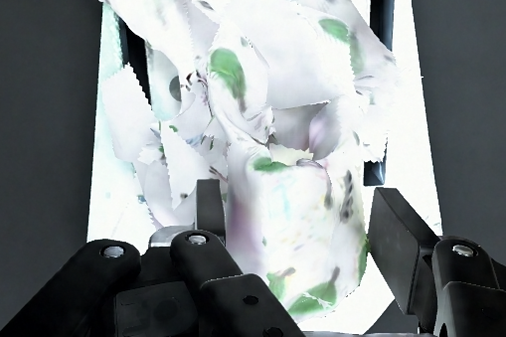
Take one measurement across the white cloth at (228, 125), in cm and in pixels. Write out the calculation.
Physical size ~ 13.5 cm
Edges: (117, 159), (412, 70)
Size in the image = sqrt((412 - 117)**2 + (159 - 70)**2) = 308 px
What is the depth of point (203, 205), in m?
0.145
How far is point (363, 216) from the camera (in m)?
0.166
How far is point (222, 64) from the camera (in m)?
0.163
